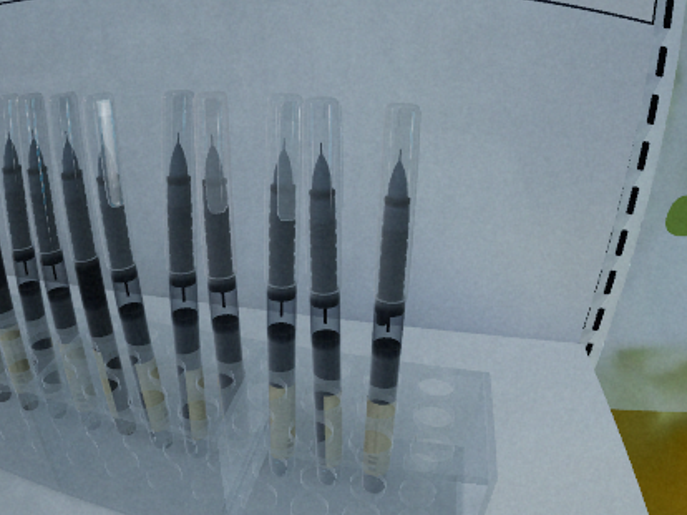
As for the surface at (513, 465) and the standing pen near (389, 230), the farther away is the surface at (513, 465).
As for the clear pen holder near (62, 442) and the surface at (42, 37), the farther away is the surface at (42, 37).
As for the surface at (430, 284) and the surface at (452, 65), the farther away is the surface at (430, 284).
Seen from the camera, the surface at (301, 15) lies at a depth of 239 mm.
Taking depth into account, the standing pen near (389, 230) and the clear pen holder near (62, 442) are 143 mm apart.
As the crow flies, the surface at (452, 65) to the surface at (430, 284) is 119 mm.
